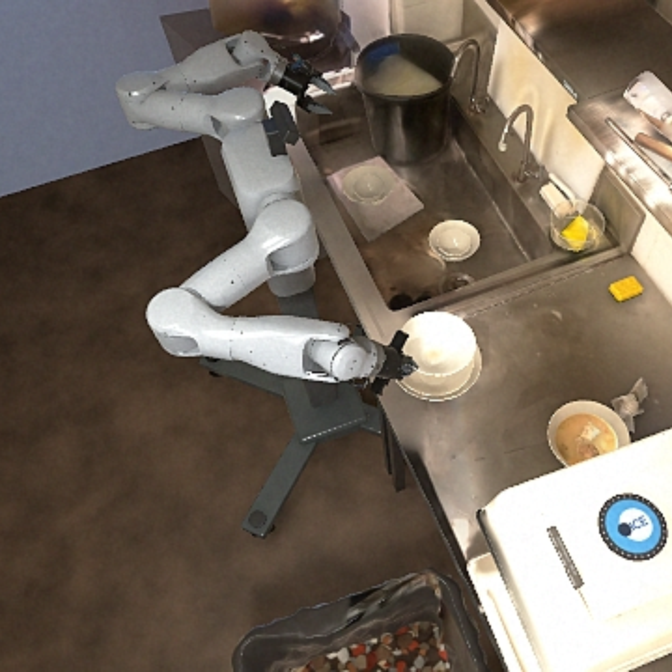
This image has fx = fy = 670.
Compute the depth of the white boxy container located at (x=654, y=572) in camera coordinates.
3.1ft

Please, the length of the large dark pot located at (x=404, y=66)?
1.3ft

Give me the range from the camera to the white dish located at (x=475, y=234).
6.5ft

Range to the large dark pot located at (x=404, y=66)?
7.0ft

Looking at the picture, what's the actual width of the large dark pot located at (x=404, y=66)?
0.8ft

